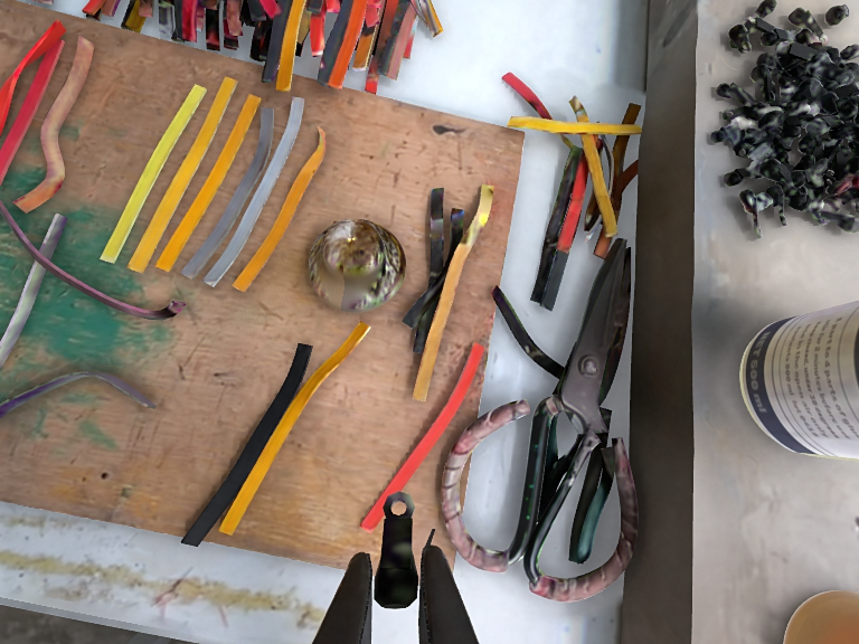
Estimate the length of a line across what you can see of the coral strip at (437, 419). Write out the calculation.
Actual span ≈ 13.3 cm
Edges: (368, 532), (483, 347)
Span in pixels = √((483 − 368)² + (532 − 347)²) = 218 px
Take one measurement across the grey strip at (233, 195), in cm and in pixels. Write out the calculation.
Actual span ≈ 12.8 cm
Edges: (192, 280), (273, 114)
Span in pixels = √((273 − 192)² + (280 − 114)²) = 185 px
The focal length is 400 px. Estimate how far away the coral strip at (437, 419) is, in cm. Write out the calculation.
Distance = focal length × actual span ÷ span in pixels = 400 × 13.3 ÷ 218 = 24.4 cm
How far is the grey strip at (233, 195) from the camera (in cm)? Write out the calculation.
Distance = focal length × actual span ÷ span in pixels = 400 × 12.8 ÷ 185 = 27.7 cm
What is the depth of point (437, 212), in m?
0.28
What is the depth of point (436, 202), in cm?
28.0
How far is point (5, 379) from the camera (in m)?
0.24
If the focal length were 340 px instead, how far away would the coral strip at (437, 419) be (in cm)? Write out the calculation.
Distance = focal length × actual span ÷ span in pixels = 340 × 13.3 ÷ 218 = 20.7 cm
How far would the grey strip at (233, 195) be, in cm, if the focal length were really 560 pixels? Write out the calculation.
Distance = focal length × actual span ÷ span in pixels = 560 × 12.8 ÷ 185 = 38.7 cm
